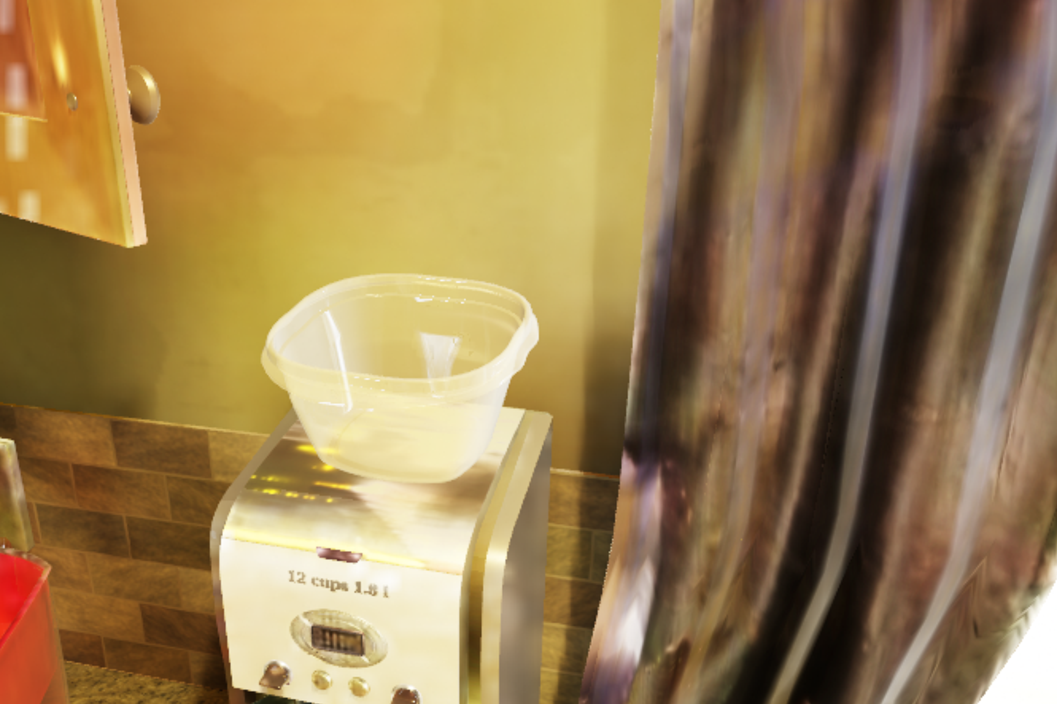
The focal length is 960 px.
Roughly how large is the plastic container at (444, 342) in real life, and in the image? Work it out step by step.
True span ≈ 14.8 cm
Edges: (262, 363), (506, 388)
Span in the image = √((506 - 262)² + (388 - 363)²) = 245 px
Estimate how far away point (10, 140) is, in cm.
52.9
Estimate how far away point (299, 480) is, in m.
0.603
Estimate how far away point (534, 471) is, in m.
0.634
